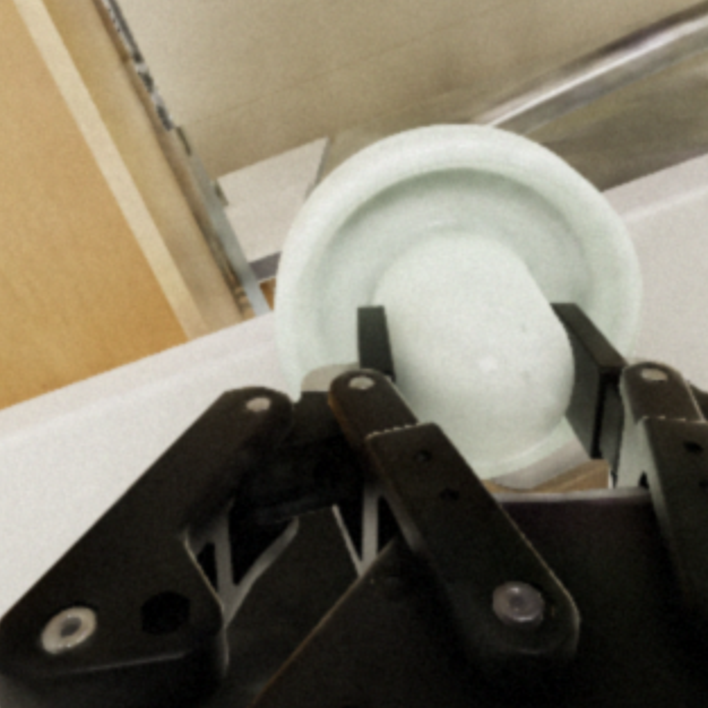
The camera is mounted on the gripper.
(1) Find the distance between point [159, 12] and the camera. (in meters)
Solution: 0.979 meters
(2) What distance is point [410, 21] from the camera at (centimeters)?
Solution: 97.5 centimeters
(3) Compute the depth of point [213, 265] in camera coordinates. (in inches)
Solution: 15.6 inches
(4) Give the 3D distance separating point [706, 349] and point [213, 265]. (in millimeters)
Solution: 269 millimeters
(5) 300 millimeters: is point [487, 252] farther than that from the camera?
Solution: No
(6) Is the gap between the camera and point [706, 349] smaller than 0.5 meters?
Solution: Yes
